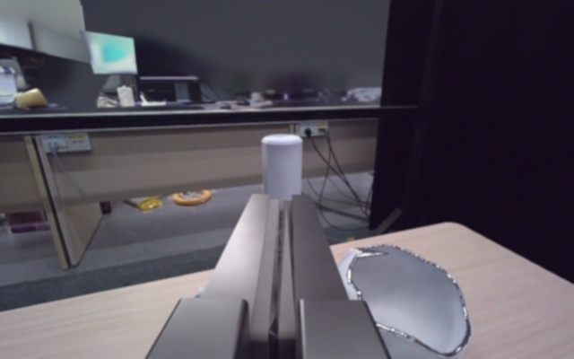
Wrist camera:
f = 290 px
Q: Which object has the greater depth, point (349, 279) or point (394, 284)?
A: point (394, 284)
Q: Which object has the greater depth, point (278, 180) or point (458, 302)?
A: point (458, 302)
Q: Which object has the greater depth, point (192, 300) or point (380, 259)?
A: point (380, 259)
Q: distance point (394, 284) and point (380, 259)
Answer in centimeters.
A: 4 centimeters
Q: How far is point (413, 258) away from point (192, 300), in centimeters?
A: 36 centimeters
